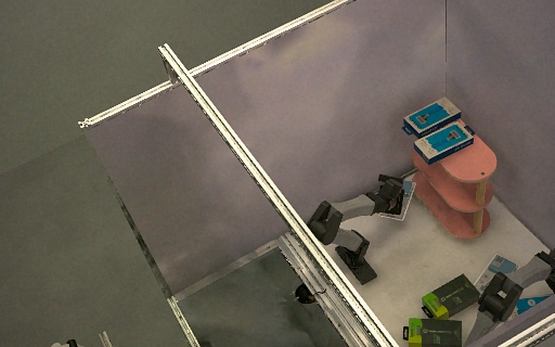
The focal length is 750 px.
[request] Is the surface at x=323, y=285 farther from the camera than the surface at x=125, y=150, or is it the other way around?
[reply] The more distant is the surface at x=323, y=285.
[request] Is the surface at x=412, y=67 farther from the camera than the surface at x=201, y=121, or is it the other way around?
[reply] The more distant is the surface at x=412, y=67.
[request] Is the surface at x=387, y=272 farther from the camera than the surface at x=115, y=170, or is it the other way around?
[reply] The more distant is the surface at x=387, y=272.
[request] The surface at x=125, y=150 from the pink shelf at x=464, y=202, distance? In m, please.
[reply] Close to 1.25 m.
[request] What's the range from the camera to the pink shelf at x=464, y=202? In m, please.
[reply] 2.76 m, roughly.
